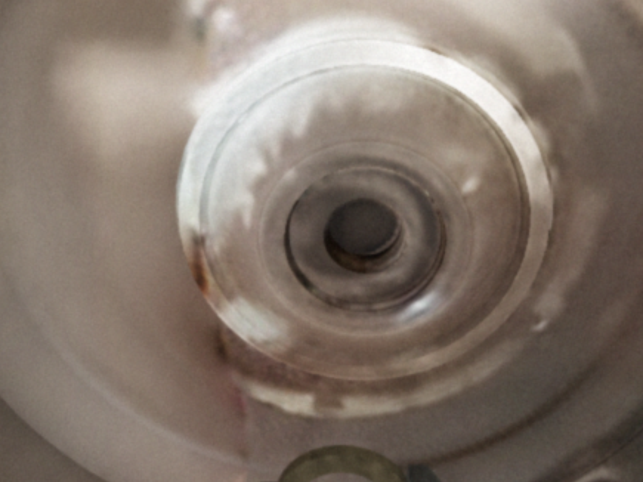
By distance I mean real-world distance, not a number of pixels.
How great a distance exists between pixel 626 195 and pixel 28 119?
0.088 metres

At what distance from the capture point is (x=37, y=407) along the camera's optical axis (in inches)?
5.01

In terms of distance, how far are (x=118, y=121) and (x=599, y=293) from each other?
0.078 meters

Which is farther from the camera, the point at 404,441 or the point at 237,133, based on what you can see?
the point at 404,441

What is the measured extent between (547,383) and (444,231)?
4.0 centimetres

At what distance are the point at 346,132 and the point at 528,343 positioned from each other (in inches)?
1.97

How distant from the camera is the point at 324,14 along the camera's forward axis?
0.335 ft

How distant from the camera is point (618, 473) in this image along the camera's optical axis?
121 millimetres

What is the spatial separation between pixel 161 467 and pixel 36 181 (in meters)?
0.053

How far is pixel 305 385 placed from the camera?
128 mm

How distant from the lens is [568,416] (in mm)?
129

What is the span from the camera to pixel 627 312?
122mm

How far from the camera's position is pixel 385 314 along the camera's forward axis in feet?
0.369

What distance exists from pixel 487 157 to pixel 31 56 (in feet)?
0.211

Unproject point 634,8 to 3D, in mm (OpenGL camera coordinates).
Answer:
(42, 31, -101)

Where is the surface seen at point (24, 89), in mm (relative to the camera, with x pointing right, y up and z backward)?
(-42, 21, -110)

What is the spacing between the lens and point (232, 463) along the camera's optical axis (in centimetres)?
13.8

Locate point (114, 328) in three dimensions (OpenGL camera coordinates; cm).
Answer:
(-3.4, -1.4, -12.7)

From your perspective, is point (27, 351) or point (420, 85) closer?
point (420, 85)

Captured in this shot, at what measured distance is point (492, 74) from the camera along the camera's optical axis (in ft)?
0.342

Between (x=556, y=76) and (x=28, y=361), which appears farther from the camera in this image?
(x=28, y=361)
